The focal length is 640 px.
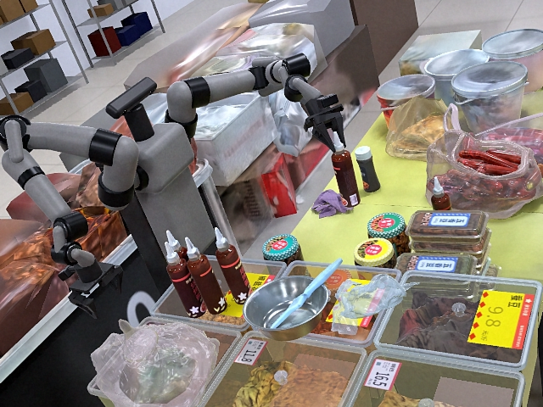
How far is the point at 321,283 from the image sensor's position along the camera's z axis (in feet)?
4.632

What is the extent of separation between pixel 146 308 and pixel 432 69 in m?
1.505

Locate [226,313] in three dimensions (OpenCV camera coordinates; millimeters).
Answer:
(-109, 263, 1521)

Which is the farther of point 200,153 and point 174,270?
point 200,153

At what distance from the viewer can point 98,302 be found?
2.424 meters

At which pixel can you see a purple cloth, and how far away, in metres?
(327, 196), 2.143 metres

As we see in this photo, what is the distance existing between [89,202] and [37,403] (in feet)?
2.691

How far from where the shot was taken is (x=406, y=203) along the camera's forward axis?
6.699 feet

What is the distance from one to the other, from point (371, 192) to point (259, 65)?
1.919 ft

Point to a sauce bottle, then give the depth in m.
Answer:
[192,303], 1.511 m

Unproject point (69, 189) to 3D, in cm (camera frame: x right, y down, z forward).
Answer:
(-89.8, -6.2, 281.9)

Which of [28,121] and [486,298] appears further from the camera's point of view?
[28,121]

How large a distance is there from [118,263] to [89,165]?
47.8 centimetres

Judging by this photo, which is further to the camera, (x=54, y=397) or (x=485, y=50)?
(x=485, y=50)

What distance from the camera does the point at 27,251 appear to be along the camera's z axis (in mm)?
2459

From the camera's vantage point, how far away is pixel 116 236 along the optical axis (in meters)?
2.535

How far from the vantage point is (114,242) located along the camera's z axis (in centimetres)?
252.8

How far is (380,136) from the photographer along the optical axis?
2.473 m

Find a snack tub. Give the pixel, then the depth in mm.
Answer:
[433,231], 1532 mm

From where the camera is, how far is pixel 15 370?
213.5 cm
